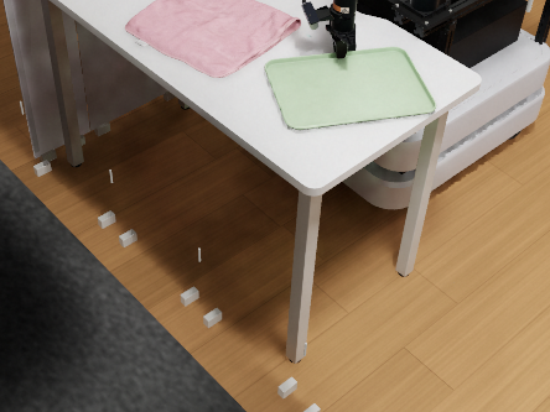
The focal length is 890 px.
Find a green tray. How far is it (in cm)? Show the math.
Location: (378, 74)
Opposite edges: (275, 96), (421, 77)
Size in pixels = sqrt((421 - 275)^2 + (96 - 77)^2) = 147 px
True size ≈ 37.1 cm
Distance from the camera = focal length * true size / size in pixels = 890 * 37.1 / 147 = 224.6 cm
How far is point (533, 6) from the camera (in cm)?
390.2
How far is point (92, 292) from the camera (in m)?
2.594
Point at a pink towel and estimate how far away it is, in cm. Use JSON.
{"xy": [205, 41], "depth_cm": 224.1}
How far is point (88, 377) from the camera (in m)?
2.389
